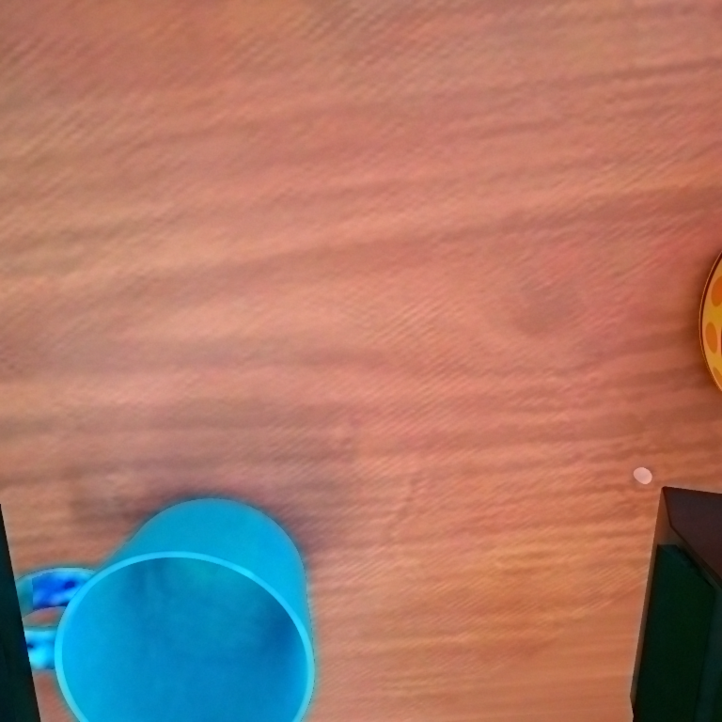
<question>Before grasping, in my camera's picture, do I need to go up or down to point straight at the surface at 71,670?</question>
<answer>Down</answer>
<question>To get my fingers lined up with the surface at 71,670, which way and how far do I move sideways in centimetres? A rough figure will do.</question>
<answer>Left 6 cm</answer>
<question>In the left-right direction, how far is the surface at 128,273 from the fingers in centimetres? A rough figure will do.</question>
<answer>Left 5 cm</answer>
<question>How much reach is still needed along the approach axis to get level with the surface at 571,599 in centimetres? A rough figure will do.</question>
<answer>~12 cm</answer>
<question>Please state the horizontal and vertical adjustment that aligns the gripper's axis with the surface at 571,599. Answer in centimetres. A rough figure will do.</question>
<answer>Right 6 cm, then down 9 cm</answer>
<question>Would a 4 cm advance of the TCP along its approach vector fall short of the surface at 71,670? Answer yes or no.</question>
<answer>Yes</answer>
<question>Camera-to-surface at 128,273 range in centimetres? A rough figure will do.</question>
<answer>~20 cm</answer>
